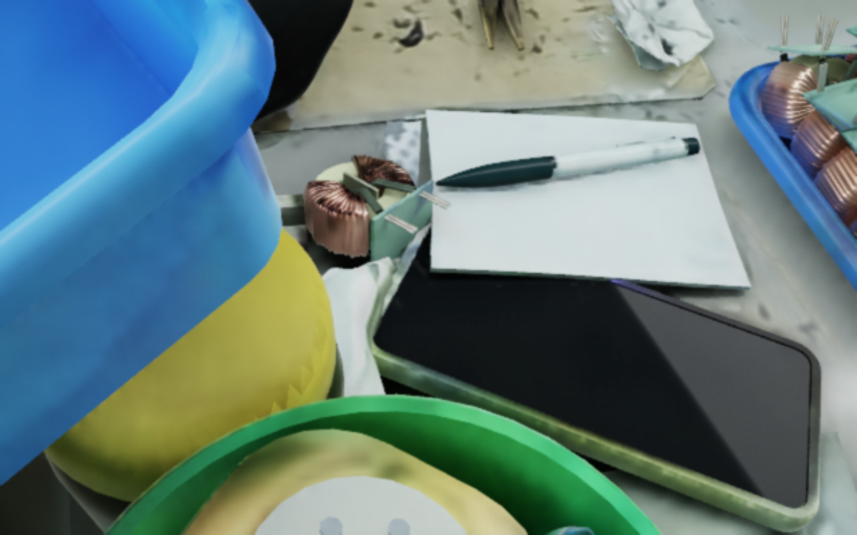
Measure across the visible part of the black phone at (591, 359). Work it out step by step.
Physical span ~ 15.8 cm
Edge pixels: (393, 282), (819, 449)
Span in the image = sqrt((819 - 393)**2 + (449 - 282)**2) = 458 px
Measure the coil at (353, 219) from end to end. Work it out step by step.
Physical span ~ 4.4 cm
Edge pixels: (325, 248), (404, 169)
Span in the image = sqrt((404 - 325)**2 + (248 - 169)**2) = 112 px
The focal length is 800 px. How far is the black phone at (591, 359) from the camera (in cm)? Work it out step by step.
Depth = focal length * physical span / span in the image = 800 * 15.8 / 458 = 27.6 cm
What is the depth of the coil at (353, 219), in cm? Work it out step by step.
Depth = focal length * physical span / span in the image = 800 * 4.4 / 112 = 31.4 cm
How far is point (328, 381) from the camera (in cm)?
20.1
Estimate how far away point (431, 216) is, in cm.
31.9
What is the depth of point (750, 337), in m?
0.304
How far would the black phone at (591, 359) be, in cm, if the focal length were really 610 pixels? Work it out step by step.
Depth = focal length * physical span / span in the image = 610 * 15.8 / 458 = 21.0 cm
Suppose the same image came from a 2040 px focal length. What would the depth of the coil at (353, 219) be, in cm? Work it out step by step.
Depth = focal length * physical span / span in the image = 2040 * 4.4 / 112 = 80.1 cm
